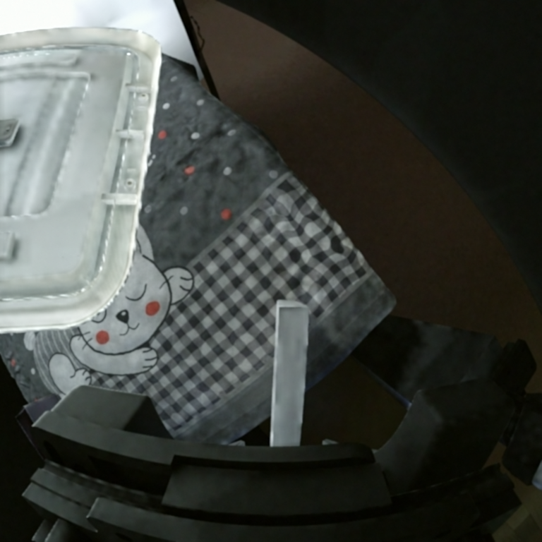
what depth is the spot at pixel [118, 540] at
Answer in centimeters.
It's roughly 2.1 centimeters from the lens.
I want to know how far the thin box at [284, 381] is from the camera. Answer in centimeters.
I'd say 17.9 centimeters.
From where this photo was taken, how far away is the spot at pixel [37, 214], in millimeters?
Looks like 123 millimeters.
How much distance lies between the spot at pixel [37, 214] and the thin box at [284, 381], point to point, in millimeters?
Approximately 190 millimeters.
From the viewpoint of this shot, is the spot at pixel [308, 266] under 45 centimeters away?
Yep.
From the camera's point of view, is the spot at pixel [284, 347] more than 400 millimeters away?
Nope.
